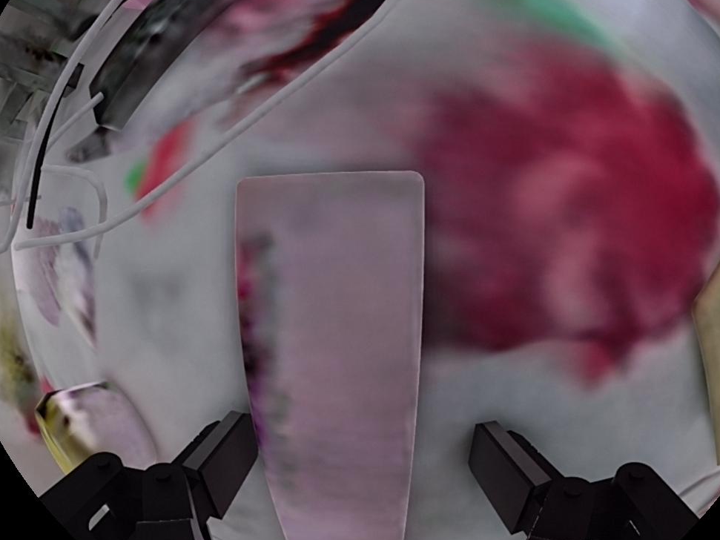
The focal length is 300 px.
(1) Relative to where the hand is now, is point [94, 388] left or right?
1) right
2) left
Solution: 2) left
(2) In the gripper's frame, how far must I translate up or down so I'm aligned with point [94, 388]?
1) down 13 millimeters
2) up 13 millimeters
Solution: 1) down 13 millimeters
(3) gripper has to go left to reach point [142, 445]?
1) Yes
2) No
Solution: 1) Yes
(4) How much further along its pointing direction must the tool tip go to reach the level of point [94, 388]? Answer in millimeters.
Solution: 6 millimeters
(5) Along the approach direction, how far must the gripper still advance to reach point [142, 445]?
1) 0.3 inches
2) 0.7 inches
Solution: 1) 0.3 inches
